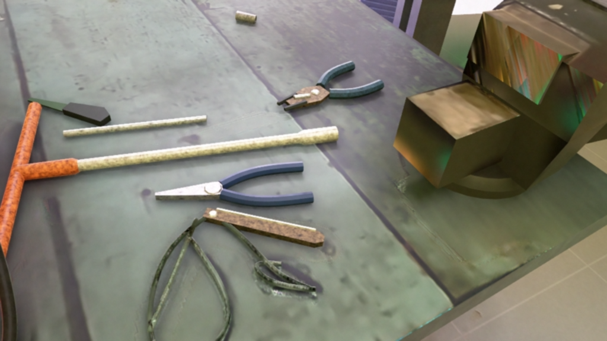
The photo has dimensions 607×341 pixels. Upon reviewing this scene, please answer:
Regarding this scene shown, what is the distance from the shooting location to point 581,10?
1.223 feet

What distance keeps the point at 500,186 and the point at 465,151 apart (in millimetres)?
73

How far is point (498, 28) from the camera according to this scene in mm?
375

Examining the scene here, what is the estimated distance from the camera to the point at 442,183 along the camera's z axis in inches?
15.25

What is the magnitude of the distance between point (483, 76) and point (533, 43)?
5.6 cm

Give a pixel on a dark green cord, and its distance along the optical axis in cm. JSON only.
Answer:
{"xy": [151, 327], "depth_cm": 30.2}

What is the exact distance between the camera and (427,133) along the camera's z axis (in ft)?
1.246

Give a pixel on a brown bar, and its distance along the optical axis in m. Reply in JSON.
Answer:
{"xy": [294, 235], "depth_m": 0.367}

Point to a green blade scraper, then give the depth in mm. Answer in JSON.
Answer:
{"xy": [91, 116], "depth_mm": 456}

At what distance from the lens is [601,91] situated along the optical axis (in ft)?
1.070

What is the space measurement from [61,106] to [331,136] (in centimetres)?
27.8

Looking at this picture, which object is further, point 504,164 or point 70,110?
point 70,110

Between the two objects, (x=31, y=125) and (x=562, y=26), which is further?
(x=31, y=125)

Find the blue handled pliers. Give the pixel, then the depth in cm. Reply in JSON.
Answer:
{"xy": [211, 191], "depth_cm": 39.2}

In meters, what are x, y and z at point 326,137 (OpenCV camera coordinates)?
(0.023, -0.033, 0.458)

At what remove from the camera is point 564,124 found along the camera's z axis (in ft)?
1.156

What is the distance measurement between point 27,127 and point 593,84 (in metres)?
0.474

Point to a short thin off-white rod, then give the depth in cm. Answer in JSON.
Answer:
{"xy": [111, 129], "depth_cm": 44.9}

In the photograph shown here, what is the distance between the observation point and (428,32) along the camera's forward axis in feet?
3.325

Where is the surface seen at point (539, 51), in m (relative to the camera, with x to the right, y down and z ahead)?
(0.180, -0.091, 0.349)

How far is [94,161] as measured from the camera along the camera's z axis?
1.323 feet

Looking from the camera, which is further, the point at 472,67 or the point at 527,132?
the point at 472,67
